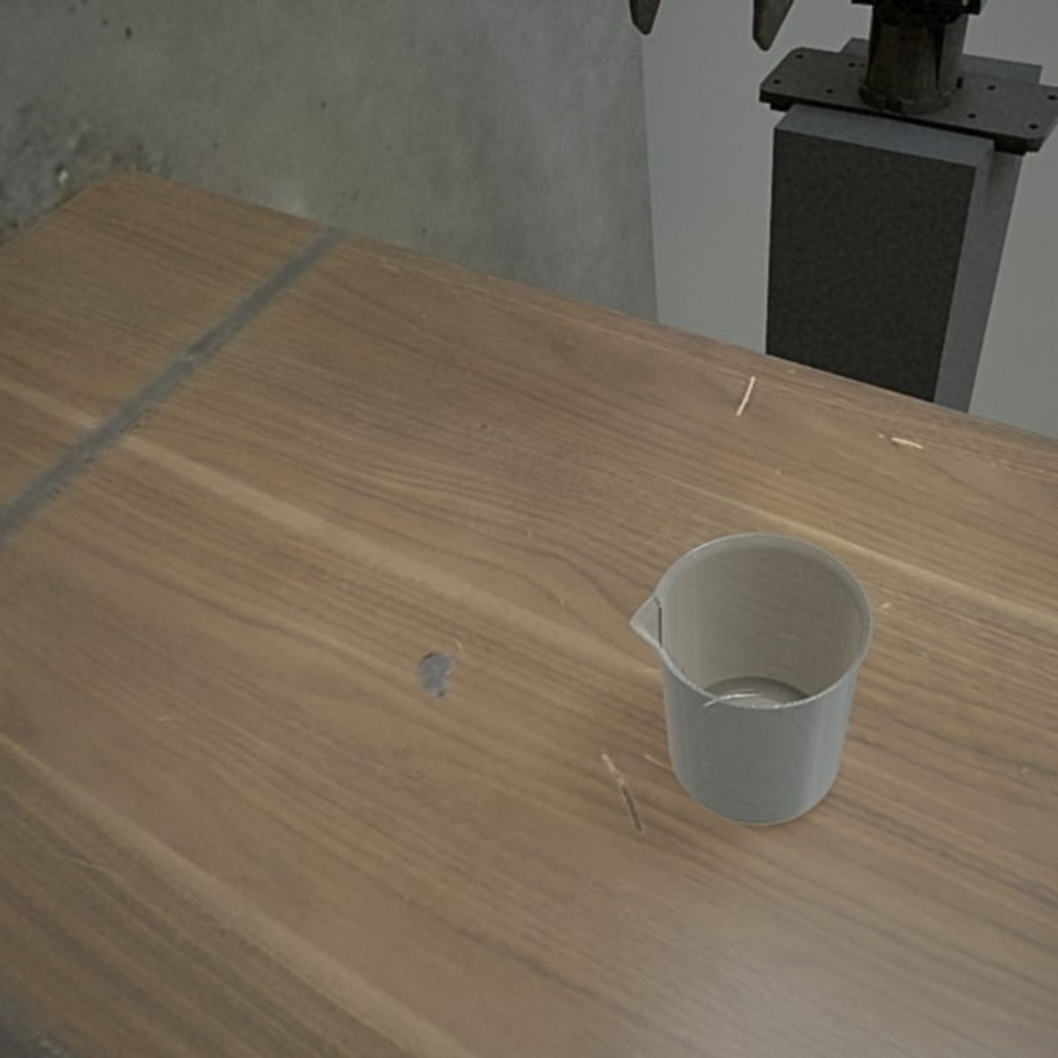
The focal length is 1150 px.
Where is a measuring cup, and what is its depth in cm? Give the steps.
Location: (741, 685)
Edges: (726, 536), (809, 809)
Apparent size = sqrt((809 - 726)**2 + (809 - 536)**2) = 285 px
Actual size ~ 11.1 cm
Depth = focal length * actual size / apparent size = 1150 * 11.1 / 285 = 44.8 cm
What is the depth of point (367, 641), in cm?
53.8
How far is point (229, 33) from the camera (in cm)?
91.8
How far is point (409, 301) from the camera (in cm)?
71.3
